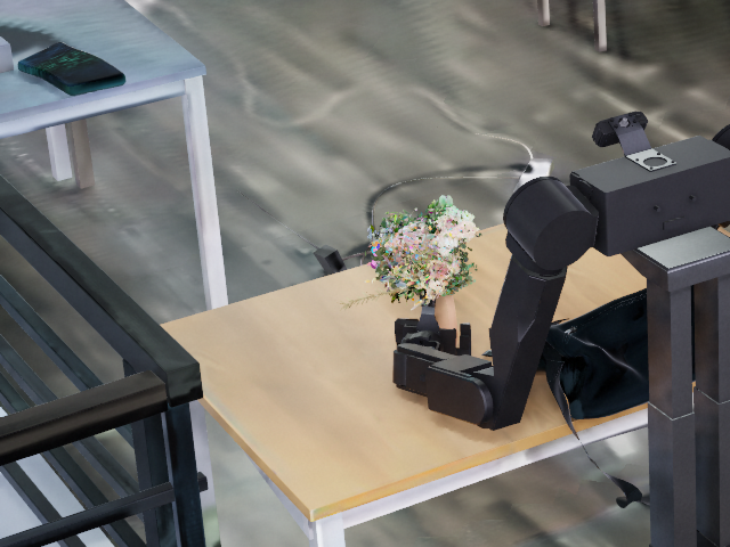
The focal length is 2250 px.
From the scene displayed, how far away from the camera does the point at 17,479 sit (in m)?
4.96

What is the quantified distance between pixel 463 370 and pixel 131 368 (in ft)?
1.90

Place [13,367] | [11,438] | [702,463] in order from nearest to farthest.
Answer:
[11,438]
[702,463]
[13,367]

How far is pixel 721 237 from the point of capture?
374.1cm

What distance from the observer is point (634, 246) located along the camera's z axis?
12.220 ft

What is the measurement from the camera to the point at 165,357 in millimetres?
3829

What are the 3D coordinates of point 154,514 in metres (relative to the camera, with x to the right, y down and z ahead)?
(-0.379, 0.435, 4.062)

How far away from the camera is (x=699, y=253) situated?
12.117ft

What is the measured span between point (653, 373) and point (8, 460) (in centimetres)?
108.4

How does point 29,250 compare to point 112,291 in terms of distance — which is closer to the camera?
point 112,291

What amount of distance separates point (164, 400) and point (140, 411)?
4.6 cm

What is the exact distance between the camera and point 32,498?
4878 mm

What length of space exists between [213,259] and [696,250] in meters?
2.54

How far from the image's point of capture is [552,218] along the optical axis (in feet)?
11.92

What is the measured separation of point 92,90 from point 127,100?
10.6 cm

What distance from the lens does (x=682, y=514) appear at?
12.703 ft

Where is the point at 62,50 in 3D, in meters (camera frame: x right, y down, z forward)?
(-0.796, -0.586, 5.929)

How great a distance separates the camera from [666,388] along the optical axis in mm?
3774

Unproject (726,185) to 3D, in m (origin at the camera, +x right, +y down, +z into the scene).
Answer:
(0.603, -0.148, 3.766)

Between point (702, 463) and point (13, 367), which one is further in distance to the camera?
point (13, 367)

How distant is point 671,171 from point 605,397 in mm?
514

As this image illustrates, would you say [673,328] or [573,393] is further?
[573,393]

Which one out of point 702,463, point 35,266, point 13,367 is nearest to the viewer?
point 702,463
